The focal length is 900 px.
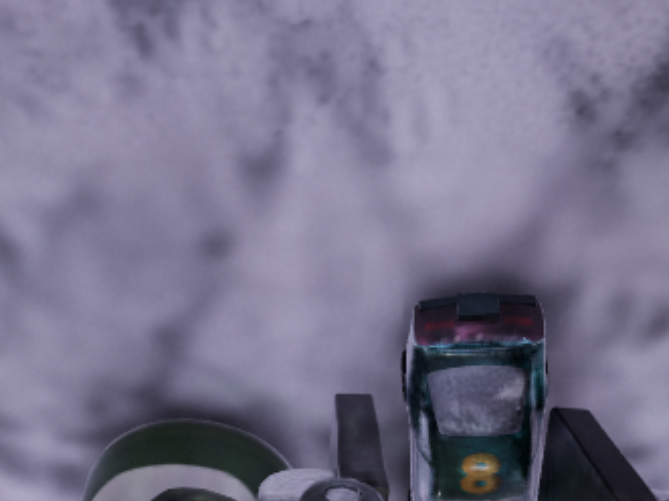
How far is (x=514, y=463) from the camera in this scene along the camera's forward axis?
16.6 cm

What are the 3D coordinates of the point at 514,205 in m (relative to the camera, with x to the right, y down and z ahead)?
(0.031, -0.008, 0.157)

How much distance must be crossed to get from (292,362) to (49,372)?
5.1 cm

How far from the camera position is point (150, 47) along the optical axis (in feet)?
0.465

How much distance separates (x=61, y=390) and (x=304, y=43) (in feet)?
0.306

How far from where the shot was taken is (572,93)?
14.5 cm

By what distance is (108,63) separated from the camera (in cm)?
14.3

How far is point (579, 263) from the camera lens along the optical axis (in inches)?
6.47

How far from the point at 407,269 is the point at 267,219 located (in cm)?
2.8

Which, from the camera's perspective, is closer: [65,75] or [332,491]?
[332,491]

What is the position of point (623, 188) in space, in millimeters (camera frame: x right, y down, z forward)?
(49, -11, 155)

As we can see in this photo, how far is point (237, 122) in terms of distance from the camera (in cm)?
14.9

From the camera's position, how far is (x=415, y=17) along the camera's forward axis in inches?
5.43

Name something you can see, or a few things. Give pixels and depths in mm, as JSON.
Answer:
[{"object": "green toy car", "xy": [465, 356], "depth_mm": 161}]

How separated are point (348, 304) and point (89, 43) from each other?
67mm

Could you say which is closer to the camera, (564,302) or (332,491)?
(332,491)

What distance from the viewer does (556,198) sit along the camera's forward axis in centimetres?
15.6

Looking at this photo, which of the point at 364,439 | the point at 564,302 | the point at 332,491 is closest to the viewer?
the point at 332,491
